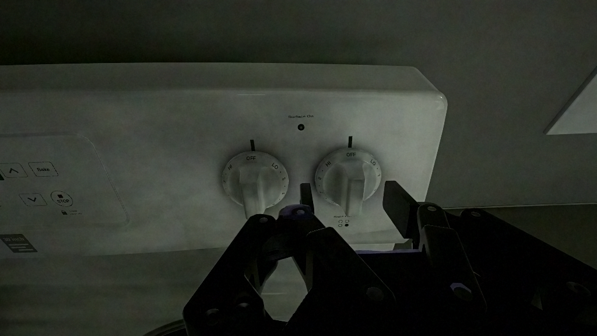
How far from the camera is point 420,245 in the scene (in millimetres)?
106

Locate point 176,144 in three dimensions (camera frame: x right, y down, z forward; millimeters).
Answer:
(-92, -17, 182)

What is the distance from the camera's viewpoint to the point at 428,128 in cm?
18.0

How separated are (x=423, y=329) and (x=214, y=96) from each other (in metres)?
0.164

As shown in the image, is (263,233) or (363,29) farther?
(363,29)

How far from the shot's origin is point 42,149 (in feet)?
0.608

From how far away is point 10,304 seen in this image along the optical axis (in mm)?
330

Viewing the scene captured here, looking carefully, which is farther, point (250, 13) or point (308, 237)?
point (250, 13)

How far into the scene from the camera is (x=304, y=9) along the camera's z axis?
0.209 metres

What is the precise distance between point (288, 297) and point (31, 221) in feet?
0.919

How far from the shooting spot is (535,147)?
326 millimetres

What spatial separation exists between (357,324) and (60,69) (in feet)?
0.897

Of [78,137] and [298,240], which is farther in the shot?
[78,137]

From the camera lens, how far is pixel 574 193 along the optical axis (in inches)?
15.67

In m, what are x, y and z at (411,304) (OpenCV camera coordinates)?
(0.035, 0.042, 0.075)

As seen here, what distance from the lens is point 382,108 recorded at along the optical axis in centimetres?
17.2

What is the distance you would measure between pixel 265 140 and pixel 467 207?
403 mm
